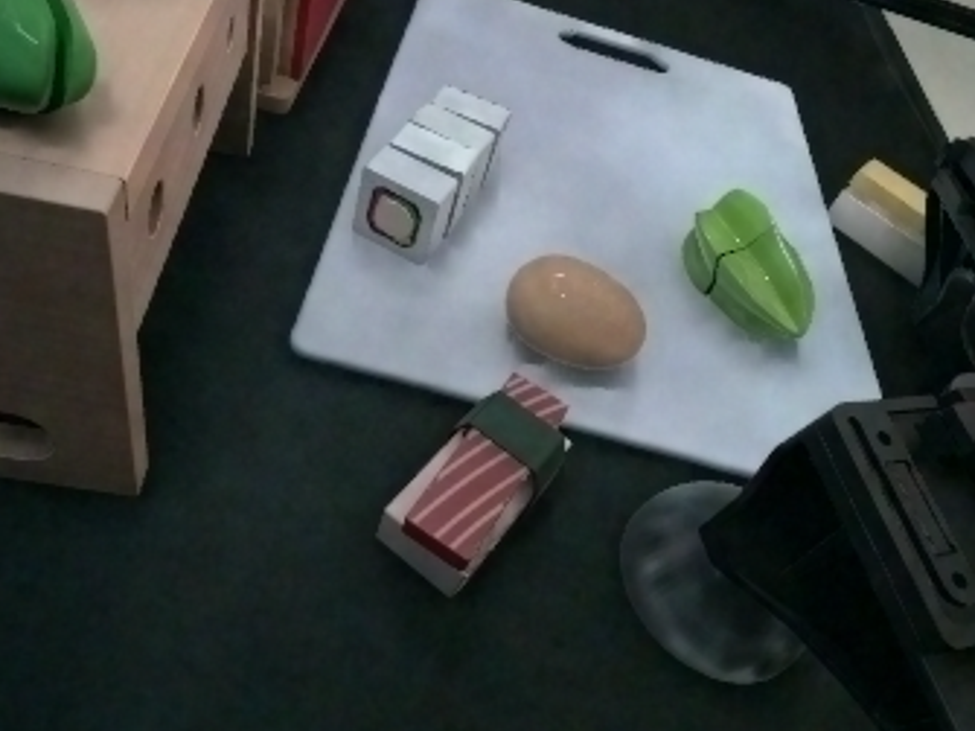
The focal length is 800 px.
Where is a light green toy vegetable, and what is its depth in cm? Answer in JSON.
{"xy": [784, 301], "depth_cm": 36.3}
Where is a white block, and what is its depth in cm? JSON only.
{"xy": [417, 208], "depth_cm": 34.0}
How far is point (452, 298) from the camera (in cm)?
35.3
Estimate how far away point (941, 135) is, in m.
0.607
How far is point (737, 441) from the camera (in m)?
0.340
